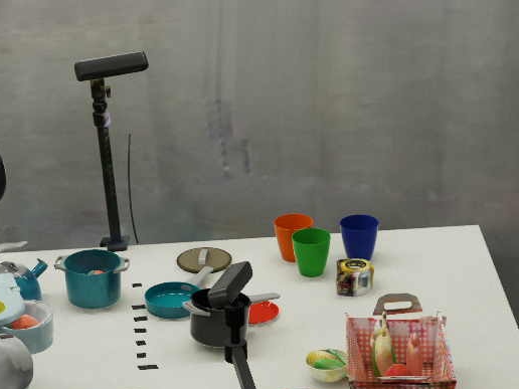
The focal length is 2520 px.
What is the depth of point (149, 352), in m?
4.762
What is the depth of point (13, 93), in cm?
534.2
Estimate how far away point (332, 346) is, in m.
4.750
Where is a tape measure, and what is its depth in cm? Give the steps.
Position in the image: (355, 271)
Endpoints: (335, 277), (373, 277)
Apparent size = 373 - 335 = 38 px
True size ~ 7.6 cm
Depth = focal length * true size / apparent size = 2520 * 7.6 / 38 = 504.0 cm
